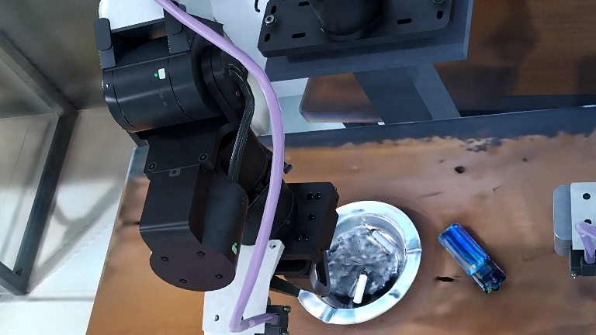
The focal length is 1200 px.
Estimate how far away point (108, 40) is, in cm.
76.6
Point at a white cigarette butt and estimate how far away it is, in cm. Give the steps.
Pixel: (359, 294)
Endpoints: (356, 303), (365, 270)
Apparent size = √((365 - 356)² + (303 - 270)²) = 34 px
Physical size ≈ 3.0 cm
Depth = focal length × physical size / apparent size = 1200 × 3.0 / 34 = 105.9 cm
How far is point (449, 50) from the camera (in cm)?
112.7
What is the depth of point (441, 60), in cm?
113.6
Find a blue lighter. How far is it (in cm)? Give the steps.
Pixel: (466, 253)
Endpoints: (462, 268), (482, 250)
Apparent size = √((482 - 462)² + (268 - 250)²) = 27 px
Physical size ≈ 2.3 cm
Depth = focal length × physical size / apparent size = 1200 × 2.3 / 27 = 102.2 cm
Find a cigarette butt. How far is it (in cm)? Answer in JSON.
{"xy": [379, 236], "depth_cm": 104.7}
